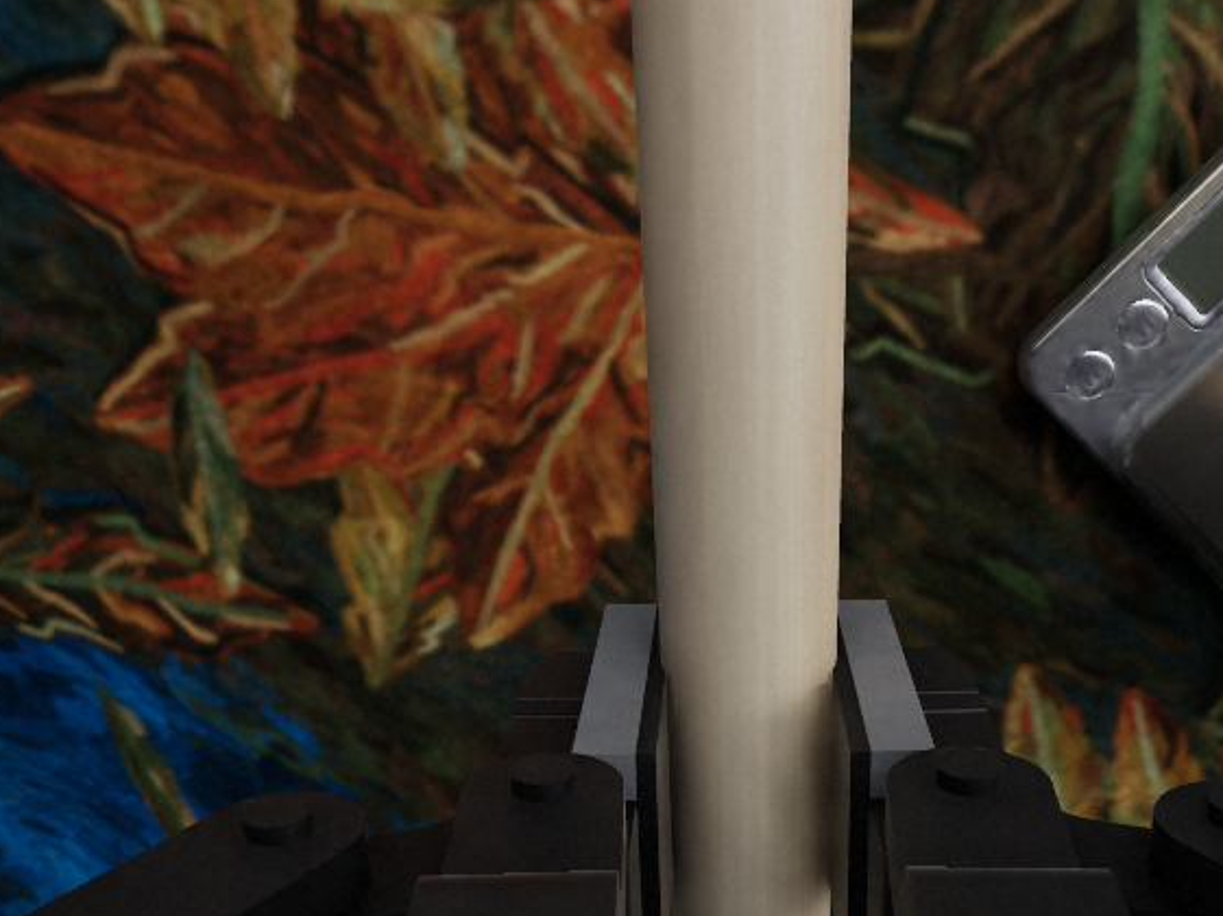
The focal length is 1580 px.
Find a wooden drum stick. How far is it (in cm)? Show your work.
Pixel: (729, 570)
Endpoints: (650, 428), (841, 428)
Size in pixels = 841 - 650 = 191 px
Actual size: about 1.5 cm
Distance = focal length * actual size / size in pixels = 1580 * 1.5 / 191 = 12.4 cm
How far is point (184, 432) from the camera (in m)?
0.327
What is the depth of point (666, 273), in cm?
12.0
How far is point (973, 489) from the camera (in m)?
0.329
